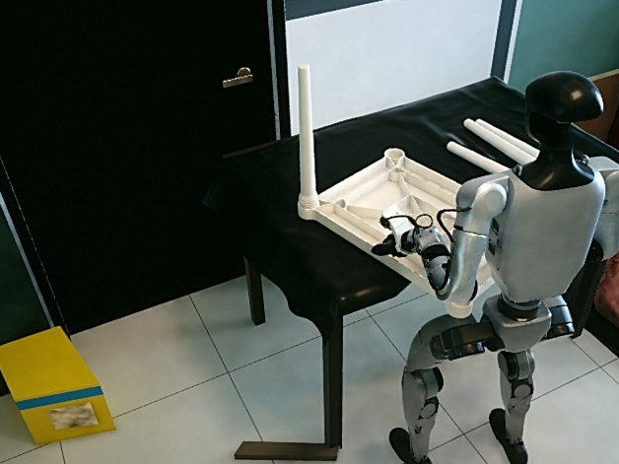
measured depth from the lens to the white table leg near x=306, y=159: 5 feet
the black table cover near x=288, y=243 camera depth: 6 feet
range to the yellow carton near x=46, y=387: 7 feet
